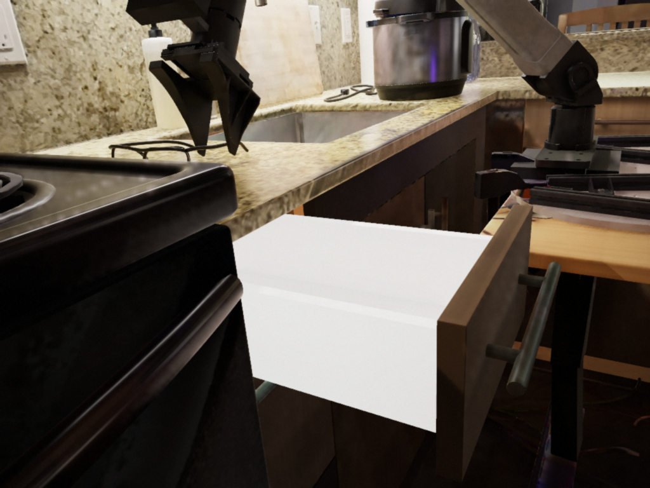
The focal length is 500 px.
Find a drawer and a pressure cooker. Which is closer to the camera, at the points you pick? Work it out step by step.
Drawer: pixel (318, 283), depth ≈ 60.4 cm
Pressure cooker: pixel (431, 48), depth ≈ 115.8 cm
Comparison: 60.4 < 115.8
Closer: drawer
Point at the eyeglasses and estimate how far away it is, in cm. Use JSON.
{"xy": [159, 155], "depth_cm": 60.5}
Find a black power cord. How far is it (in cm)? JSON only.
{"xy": [345, 92], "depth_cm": 150.2}
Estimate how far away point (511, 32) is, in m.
0.664
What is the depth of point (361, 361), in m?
0.381
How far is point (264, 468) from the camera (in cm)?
40.6
